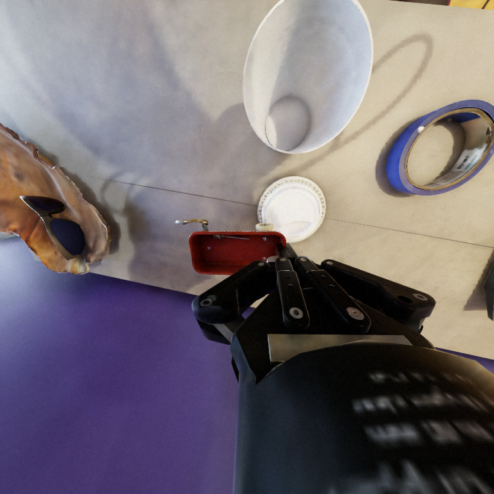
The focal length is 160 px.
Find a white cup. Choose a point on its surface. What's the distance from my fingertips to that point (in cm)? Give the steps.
Where the fingertips would meet: at (283, 251), depth ≈ 16.9 cm
White cup: at (300, 71), depth ≈ 15.4 cm
Forward = object depth - fingertip depth = 15.4 - 16.9 = -1.5 cm
Right of the fingertips ≈ 1.5 cm
Down from the fingertips ≈ -17.8 cm
Straight-line distance = √(forward² + right² + down²) = √((-1.5)² + 1.5² + (-17.8)²) = 17.9 cm
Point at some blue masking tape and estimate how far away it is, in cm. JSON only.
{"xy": [482, 132], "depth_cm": 17.4}
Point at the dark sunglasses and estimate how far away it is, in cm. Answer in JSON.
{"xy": [63, 239], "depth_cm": 26.7}
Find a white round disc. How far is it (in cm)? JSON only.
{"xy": [302, 180], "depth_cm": 22.4}
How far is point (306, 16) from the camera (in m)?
0.107
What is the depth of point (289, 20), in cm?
10.8
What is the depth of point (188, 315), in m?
0.343
